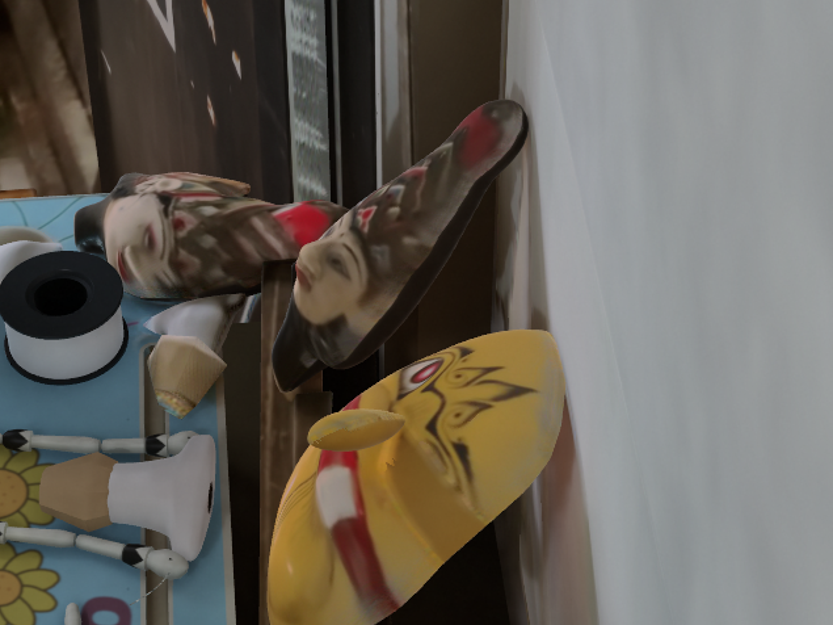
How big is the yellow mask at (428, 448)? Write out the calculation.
True span ≈ 21.9 cm
Opposite edges: (267, 599), (552, 334)
Span in the image = √((552 - 267)² + (599 - 334)²) = 389 px
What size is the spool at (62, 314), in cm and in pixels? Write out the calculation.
True span ≈ 9.6 cm
Opposite edges: (52, 252), (74, 384)
Span in the image = √((74 - 52)² + (384 - 252)²) = 134 px
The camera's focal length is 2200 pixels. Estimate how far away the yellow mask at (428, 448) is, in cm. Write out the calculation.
Depth = focal length · true span / span in the image = 2200 · 21.9 / 389 = 123.9 cm
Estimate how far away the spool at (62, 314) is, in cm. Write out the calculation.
Depth = focal length · true span / span in the image = 2200 · 9.6 / 134 = 157.6 cm
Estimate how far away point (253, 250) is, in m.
1.51
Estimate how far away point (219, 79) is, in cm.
175.3
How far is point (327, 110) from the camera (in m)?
1.59
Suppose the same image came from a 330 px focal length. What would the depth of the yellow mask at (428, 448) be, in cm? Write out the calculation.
Depth = focal length · true span / span in the image = 330 · 21.9 / 389 = 18.6 cm
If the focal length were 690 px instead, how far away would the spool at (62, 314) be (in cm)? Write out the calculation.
Depth = focal length · true span / span in the image = 690 · 9.6 / 134 = 49.4 cm
